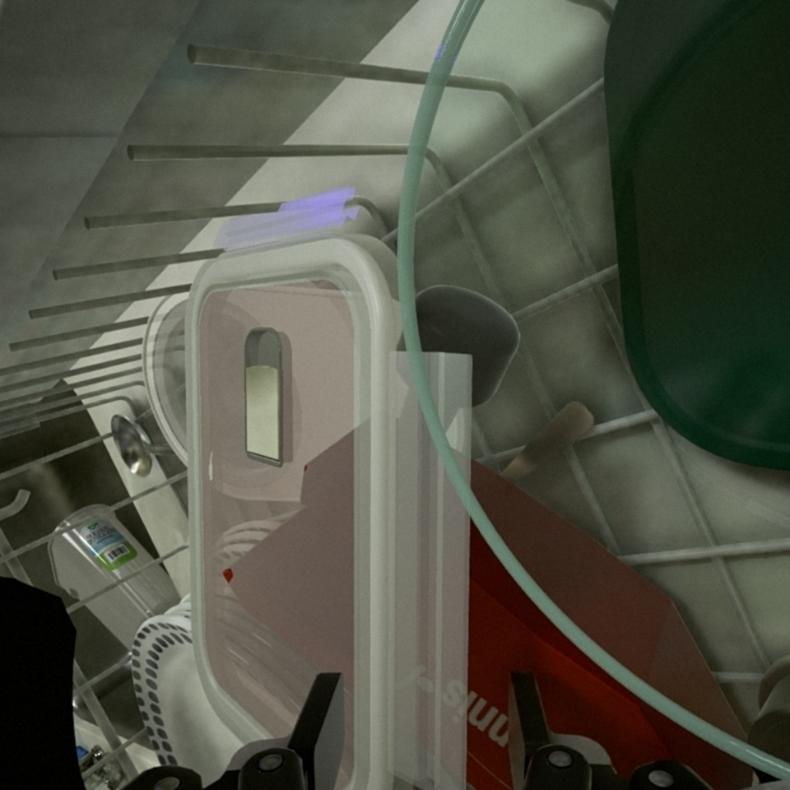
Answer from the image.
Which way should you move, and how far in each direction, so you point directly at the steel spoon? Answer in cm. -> The move is 21.3 cm left and 3.6 cm up.
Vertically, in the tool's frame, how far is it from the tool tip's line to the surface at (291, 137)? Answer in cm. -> 17.9 cm up in the tool frame.
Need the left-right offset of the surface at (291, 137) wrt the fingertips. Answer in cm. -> It comes to 5.7 cm left.
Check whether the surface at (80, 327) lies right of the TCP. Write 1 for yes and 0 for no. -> 0
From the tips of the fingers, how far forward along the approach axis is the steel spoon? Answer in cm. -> 26.4 cm more.
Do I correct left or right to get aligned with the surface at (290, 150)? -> Confirmed: left.
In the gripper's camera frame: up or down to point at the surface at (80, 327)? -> Up.
